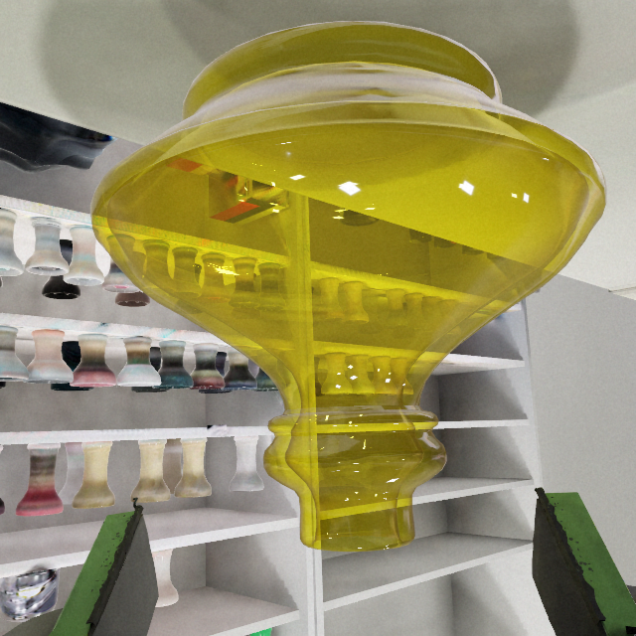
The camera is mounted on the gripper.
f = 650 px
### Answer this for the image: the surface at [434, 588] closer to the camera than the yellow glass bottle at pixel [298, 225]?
No

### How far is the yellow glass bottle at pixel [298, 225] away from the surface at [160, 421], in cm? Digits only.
121.5

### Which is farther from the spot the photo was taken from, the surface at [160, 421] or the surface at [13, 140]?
surface at [160, 421]

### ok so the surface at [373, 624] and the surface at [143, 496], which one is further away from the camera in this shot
surface at [373, 624]

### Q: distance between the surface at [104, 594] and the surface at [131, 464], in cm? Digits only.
118.5

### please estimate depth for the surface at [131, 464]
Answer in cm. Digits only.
123.7

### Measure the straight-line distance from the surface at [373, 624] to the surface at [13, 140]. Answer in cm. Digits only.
134.1

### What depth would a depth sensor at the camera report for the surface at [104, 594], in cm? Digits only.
11.8

